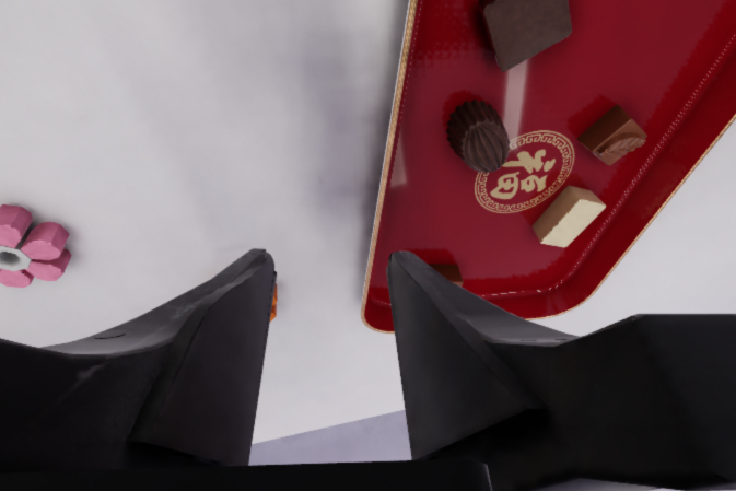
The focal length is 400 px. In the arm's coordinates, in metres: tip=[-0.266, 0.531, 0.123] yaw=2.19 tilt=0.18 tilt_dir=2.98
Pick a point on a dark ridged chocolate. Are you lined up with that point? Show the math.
Dark ridged chocolate: pixel (476, 136)
Spot straight below the gripper: (315, 143)
Offset right in the image ≈ 0.070 m
Offset up in the image ≈ 0.012 m
Image right, in the arm's axes = (cos(yaw), sin(yaw)) = (cos(2.19), sin(2.19)) = (-0.580, 0.814)
Image up, in the arm's axes = (-sin(yaw), cos(yaw)) = (-0.814, -0.580)
Move = offset right * image right + offset up * image up = 0.070 * (-0.580, 0.814) + 0.012 * (-0.814, -0.580) = (-0.050, 0.050) m
Goal = tip + move = (-0.266, 0.531) + (-0.050, 0.050) = (-0.316, 0.581) m
Length of the move = sqrt((-0.050)^2 + 0.050^2) = 0.071 m
Lined up (within 0.02 m)? 0.071 >= 0.02, so no
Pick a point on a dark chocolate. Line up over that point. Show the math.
Dark chocolate: pixel (524, 8)
Spot straight below the gripper: (315, 143)
Offset right in the image ≈ 0.077 m
Offset up in the image ≈ 0.062 m
Image right, in the arm's axes = (cos(yaw), sin(yaw)) = (cos(2.19), sin(2.19)) = (-0.580, 0.814)
Image up, in the arm's axes = (-sin(yaw), cos(yaw)) = (-0.814, -0.580)
Move = offset right * image right + offset up * image up = 0.077 * (-0.580, 0.814) + 0.062 * (-0.814, -0.580) = (-0.095, 0.027) m
Goal = tip + move = (-0.266, 0.531) + (-0.095, 0.027) = (-0.361, 0.558) m
Length of the move = sqrt((-0.095)^2 + 0.027^2) = 0.099 m
Already lined up (within 0.02 m)? 0.099 >= 0.02, so no
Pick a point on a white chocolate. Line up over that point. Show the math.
White chocolate: pixel (577, 206)
Spot straight below the gripper: (315, 143)
Offset right in the image ≈ 0.143 m
Offset up in the image ≈ -0.041 m
Image right, in the arm's axes = (cos(yaw), sin(yaw)) = (cos(2.19), sin(2.19)) = (-0.580, 0.814)
Image up, in the arm's axes = (-sin(yaw), cos(yaw)) = (-0.814, -0.580)
Move = offset right * image right + offset up * image up = 0.143 * (-0.580, 0.814) + (-0.041) * (-0.814, -0.580) = (-0.050, 0.140) m
Goal = tip + move = (-0.266, 0.531) + (-0.050, 0.140) = (-0.316, 0.671) m
Length of the move = sqrt((-0.050)^2 + 0.140^2) = 0.149 m
Already lined up (within 0.02 m)? 0.149 >= 0.02, so no
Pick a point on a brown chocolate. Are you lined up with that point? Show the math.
Brown chocolate: pixel (618, 141)
Spot straight below the gripper: (315, 143)
Offset right in the image ≈ 0.144 m
Offset up in the image ≈ 0.003 m
Image right, in the arm's axes = (cos(yaw), sin(yaw)) = (cos(2.19), sin(2.19)) = (-0.580, 0.814)
Image up, in the arm's axes = (-sin(yaw), cos(yaw)) = (-0.814, -0.580)
Move = offset right * image right + offset up * image up = 0.144 * (-0.580, 0.814) + 0.003 * (-0.814, -0.580) = (-0.086, 0.115) m
Goal = tip + move = (-0.266, 0.531) + (-0.086, 0.115) = (-0.352, 0.646) m
Length of the move = sqrt((-0.086)^2 + 0.115^2) = 0.144 m
Lined up (within 0.02 m)? 0.144 >= 0.02, so no
